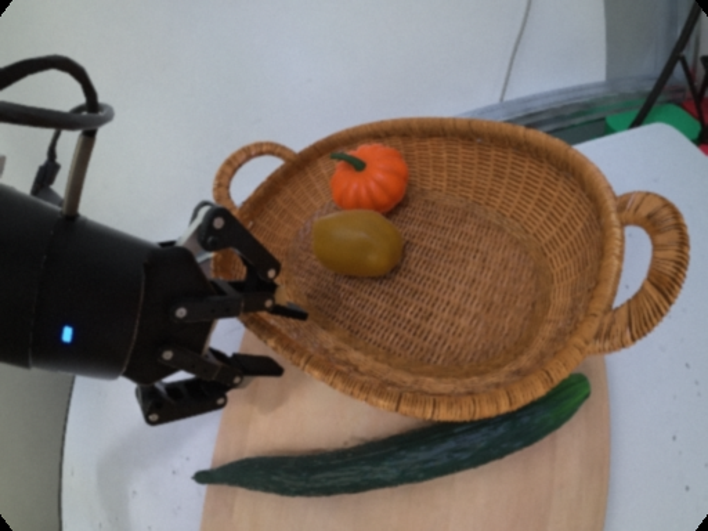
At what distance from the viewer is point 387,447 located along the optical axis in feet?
0.554

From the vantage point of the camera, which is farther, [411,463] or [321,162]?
[321,162]

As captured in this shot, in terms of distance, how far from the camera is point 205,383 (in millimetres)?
174

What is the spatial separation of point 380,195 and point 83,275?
25.1cm

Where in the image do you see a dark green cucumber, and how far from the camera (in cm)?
(378,469), 16.1 cm

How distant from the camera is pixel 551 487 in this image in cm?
13.3

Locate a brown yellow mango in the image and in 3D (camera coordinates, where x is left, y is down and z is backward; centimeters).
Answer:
(374, 235), at (-1.7, -2.5, -24.6)

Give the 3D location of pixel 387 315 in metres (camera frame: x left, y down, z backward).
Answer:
(-0.030, 0.044, -0.257)

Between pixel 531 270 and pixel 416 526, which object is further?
pixel 531 270

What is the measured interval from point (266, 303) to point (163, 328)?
6.4 cm

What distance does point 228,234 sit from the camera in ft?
0.467

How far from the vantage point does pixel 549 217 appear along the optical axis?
8.53 inches

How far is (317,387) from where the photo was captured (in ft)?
0.824

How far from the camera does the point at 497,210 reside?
0.873 feet

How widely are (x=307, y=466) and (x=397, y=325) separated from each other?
13.6cm

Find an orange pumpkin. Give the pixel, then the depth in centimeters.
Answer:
[376,168], 28.6 centimeters

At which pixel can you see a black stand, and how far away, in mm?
[640, 120], 296 mm

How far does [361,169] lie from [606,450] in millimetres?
329

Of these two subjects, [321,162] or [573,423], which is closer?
[573,423]

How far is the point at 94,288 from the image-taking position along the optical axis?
0.271ft

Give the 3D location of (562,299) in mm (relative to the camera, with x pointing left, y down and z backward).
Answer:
(-158, 26, -187)
